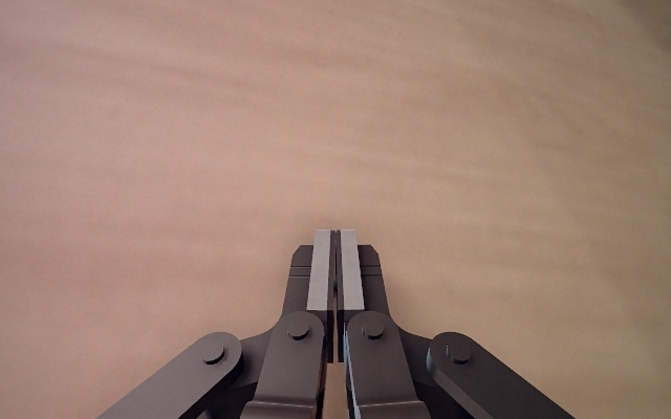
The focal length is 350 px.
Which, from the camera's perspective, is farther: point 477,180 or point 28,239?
point 477,180

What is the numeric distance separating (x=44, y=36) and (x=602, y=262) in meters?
0.269

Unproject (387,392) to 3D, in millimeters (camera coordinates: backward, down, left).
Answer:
(-68, 36, -10)

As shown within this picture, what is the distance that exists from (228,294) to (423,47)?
15.9 cm

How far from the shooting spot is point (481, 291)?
15.2 centimetres

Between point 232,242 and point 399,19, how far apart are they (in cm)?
15.0

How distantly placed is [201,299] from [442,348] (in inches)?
3.28

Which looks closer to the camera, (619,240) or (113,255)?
(113,255)

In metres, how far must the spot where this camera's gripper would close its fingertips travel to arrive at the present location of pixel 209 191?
0.057

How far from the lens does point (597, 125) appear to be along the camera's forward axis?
20.8 centimetres

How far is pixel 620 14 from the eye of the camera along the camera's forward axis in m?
0.253

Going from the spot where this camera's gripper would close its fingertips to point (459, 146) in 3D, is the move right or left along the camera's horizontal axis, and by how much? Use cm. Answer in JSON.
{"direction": "right", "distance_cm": 6.2}

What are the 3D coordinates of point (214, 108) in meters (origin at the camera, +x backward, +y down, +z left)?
(-0.144, -0.042, 0.050)

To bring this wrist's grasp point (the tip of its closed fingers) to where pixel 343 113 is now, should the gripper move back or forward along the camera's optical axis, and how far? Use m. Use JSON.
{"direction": "forward", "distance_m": 0.043}

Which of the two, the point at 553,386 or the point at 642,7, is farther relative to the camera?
the point at 642,7

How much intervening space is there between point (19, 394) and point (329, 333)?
0.093 meters

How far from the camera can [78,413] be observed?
0.103m

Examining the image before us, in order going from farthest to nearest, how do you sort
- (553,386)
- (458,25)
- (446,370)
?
(458,25) > (553,386) > (446,370)

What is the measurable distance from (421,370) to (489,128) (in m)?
0.146

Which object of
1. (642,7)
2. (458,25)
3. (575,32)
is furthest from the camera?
(642,7)

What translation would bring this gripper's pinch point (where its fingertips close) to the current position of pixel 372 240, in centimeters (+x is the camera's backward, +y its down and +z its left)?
(-2.8, -0.5, -1.6)

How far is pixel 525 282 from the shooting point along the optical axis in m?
0.160

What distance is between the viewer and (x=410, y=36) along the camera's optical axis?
0.188 m

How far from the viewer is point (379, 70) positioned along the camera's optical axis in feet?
0.572

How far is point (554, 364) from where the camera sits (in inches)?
5.96

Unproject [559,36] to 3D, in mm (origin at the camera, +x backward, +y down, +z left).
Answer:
(-225, -112, -145)

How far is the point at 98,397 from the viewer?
0.345ft
